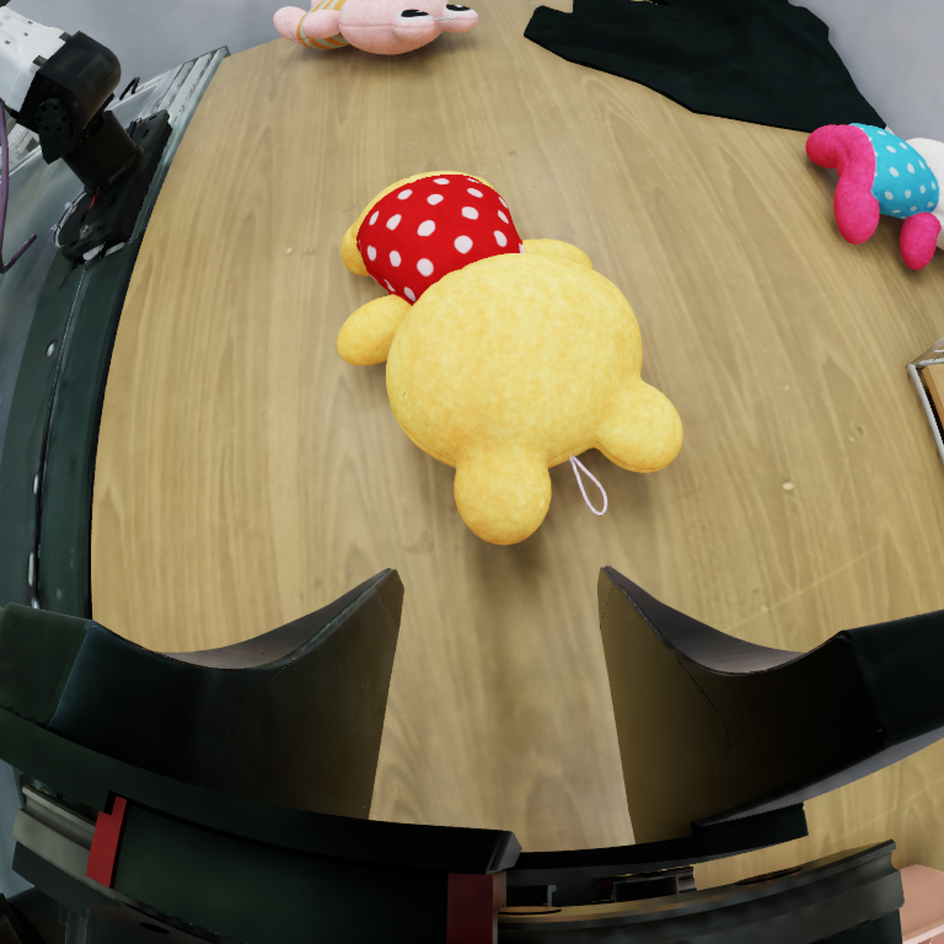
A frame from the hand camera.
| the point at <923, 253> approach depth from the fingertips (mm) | 204 |
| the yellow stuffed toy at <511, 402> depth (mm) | 168 |
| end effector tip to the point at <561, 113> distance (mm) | 353 |
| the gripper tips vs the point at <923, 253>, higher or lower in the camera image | lower |
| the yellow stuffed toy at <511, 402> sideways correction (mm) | right: 5 |
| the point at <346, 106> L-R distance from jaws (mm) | left: 136 |
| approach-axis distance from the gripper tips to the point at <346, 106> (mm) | 372 |
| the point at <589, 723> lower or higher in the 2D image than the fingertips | lower |
